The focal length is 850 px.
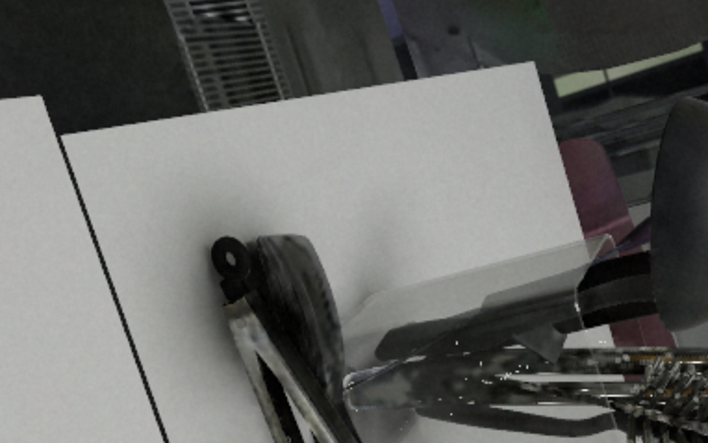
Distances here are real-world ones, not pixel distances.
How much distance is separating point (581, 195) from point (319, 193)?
0.675 m

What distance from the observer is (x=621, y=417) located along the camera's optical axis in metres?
0.424

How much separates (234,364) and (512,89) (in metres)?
0.589

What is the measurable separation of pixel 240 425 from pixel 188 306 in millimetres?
68

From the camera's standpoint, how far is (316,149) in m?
0.557

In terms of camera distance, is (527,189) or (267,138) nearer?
(267,138)

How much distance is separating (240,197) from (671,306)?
9.76 inches

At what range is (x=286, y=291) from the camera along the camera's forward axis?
452 millimetres

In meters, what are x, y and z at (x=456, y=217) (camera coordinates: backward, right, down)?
(-0.726, 0.087, -0.003)

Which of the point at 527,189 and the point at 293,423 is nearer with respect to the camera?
the point at 293,423

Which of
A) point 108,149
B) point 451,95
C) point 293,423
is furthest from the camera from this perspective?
point 451,95

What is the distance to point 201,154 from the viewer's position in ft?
1.494

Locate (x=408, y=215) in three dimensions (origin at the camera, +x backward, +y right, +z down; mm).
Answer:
(-649, 41, -4)

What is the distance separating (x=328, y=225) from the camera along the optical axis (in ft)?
1.800

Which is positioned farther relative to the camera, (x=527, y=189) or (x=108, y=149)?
(x=527, y=189)

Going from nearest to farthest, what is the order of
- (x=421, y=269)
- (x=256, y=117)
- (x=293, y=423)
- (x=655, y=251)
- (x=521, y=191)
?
1. (x=655, y=251)
2. (x=293, y=423)
3. (x=256, y=117)
4. (x=421, y=269)
5. (x=521, y=191)

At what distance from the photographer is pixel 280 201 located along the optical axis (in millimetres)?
509

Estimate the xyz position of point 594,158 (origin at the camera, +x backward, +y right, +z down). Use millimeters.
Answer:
(-1125, 314, -82)

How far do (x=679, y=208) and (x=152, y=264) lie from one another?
0.236 m

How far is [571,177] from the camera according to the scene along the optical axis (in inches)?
44.56

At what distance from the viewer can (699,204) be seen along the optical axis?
29.9 centimetres

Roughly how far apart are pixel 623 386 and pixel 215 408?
23.4 centimetres

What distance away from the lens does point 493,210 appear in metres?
0.804
